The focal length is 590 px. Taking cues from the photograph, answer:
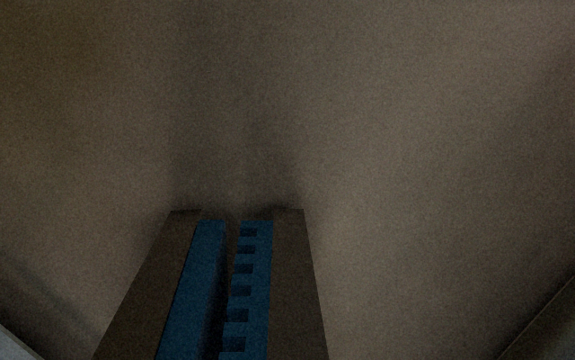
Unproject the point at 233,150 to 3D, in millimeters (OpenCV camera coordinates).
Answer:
(-6, -3, 69)

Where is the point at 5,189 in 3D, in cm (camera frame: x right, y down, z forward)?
(-3.2, 0.1, 6.7)

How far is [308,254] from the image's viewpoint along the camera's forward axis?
62 mm

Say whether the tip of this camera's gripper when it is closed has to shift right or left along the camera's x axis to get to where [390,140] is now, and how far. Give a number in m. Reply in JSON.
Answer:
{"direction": "right", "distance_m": 0.018}

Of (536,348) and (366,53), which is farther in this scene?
(536,348)

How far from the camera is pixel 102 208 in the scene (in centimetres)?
7.0

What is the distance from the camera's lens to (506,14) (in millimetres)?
66

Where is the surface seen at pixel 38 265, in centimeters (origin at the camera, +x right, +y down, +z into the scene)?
(-3.0, 1.0, 7.3)

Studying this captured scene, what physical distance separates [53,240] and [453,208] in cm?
5.1

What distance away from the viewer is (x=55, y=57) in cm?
6.0

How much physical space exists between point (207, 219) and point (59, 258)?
1.9 centimetres

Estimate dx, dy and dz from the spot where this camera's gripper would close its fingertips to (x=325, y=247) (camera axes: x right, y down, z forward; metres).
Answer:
(0.011, -0.003, 0.004)

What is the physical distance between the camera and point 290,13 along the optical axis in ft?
0.203

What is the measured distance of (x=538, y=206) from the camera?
0.264 ft

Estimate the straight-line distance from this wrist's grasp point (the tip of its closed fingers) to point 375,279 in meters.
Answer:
0.020

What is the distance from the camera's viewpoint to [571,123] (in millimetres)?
75

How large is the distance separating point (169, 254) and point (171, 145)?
0.042 feet

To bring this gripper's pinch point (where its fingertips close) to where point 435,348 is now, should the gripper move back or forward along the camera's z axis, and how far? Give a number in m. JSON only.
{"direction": "forward", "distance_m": 0.017}

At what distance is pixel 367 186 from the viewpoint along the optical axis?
2.93 inches

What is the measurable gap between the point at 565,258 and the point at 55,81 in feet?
0.237

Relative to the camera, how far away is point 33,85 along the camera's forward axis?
2.42 inches

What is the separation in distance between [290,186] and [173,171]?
0.014 m

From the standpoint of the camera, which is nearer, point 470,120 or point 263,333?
point 263,333
